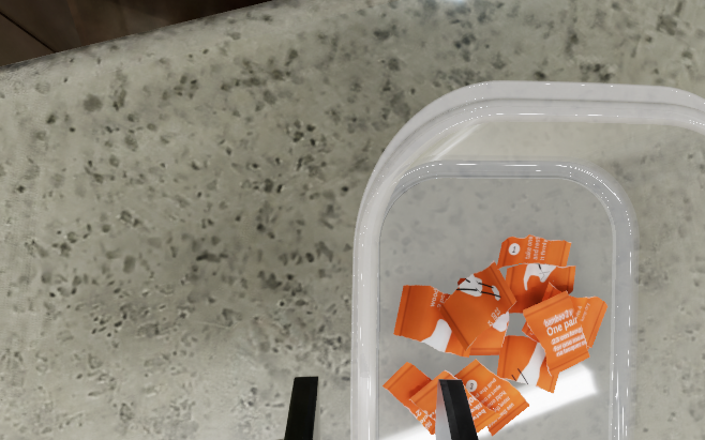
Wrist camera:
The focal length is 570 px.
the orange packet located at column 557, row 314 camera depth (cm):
20.4
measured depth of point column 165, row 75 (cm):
19.5
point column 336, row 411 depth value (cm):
20.8
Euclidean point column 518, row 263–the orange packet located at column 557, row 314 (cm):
2.3
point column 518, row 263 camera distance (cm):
21.0
